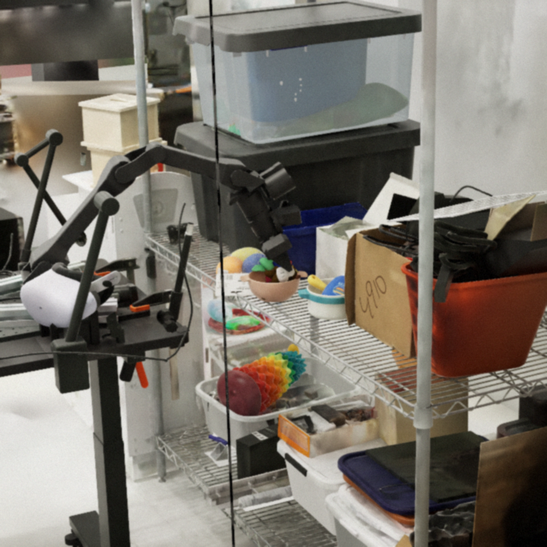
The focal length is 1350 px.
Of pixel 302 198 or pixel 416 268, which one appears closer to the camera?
pixel 416 268

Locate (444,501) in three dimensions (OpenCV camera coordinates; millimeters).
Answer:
(369, 493, 2917)

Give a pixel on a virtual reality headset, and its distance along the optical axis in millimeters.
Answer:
(55, 288), 2676 millimeters

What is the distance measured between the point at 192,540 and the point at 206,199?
893mm

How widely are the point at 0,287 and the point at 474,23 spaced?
1.72 metres

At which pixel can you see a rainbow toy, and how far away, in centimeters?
(289, 366), 373.3 centimeters

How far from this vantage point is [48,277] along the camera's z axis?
8.941 ft

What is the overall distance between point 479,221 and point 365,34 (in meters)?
0.72

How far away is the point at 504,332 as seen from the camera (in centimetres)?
259.4

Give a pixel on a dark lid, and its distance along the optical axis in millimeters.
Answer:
[289, 26], 3181 millimeters

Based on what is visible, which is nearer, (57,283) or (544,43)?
(57,283)

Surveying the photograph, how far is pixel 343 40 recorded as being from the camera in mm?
3197

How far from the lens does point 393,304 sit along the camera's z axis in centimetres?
274.2

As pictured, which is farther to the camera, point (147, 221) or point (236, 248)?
point (147, 221)

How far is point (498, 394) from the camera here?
13.673 ft

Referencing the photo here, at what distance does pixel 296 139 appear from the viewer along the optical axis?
10.965 ft

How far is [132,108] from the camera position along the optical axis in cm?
365.6

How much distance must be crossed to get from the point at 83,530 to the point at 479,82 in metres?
1.73

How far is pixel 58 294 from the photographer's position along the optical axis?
8.731 feet

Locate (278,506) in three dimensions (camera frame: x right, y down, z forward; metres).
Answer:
(0.015, 0.637, 3.693)

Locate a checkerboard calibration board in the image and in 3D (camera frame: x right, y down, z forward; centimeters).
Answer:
(507, 200), at (45.9, -14.3, 264.2)
